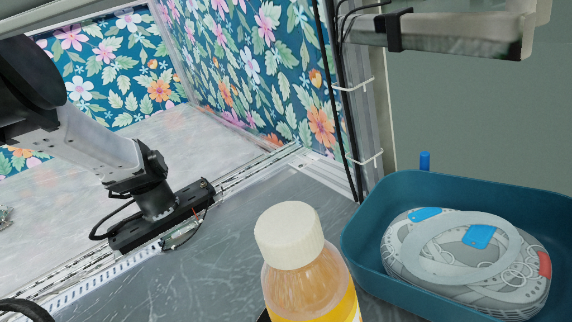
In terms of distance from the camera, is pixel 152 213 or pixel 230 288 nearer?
pixel 230 288

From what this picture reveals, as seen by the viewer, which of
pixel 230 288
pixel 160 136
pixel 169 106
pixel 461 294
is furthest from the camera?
pixel 169 106

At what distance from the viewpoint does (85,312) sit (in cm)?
45.6

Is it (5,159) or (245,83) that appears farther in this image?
(5,159)

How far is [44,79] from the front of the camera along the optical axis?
0.286 metres

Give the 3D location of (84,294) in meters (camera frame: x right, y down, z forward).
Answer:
(-0.307, 0.204, 0.490)

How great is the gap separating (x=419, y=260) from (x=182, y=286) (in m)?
0.311

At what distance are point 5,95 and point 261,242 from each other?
0.807 feet

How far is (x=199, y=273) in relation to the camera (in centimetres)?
45.9

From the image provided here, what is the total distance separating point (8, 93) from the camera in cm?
25.9

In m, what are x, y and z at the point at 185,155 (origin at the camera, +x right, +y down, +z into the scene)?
(-0.266, -0.015, 0.847)

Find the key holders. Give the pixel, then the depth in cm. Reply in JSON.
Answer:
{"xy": [435, 225], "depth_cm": 37.4}

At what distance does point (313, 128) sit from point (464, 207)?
0.314 metres

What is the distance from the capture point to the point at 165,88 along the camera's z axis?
4.197ft

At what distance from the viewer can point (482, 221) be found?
36.2 centimetres

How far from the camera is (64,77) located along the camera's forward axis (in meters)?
1.102

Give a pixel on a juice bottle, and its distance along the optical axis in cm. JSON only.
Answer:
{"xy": [319, 270], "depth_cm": 19.2}

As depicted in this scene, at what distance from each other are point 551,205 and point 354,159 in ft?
0.748

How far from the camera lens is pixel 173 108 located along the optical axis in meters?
1.250
